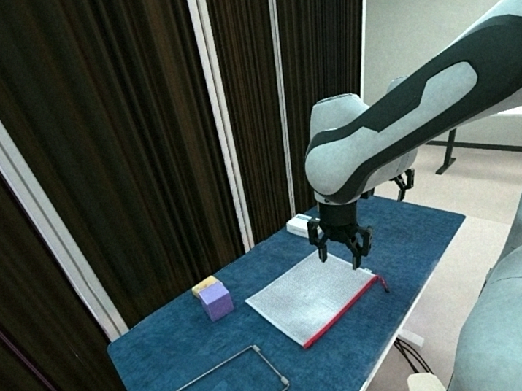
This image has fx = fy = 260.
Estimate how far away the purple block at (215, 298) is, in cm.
75.7
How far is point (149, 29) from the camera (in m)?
0.685
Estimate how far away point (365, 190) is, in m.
0.351
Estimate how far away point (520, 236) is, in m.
0.646
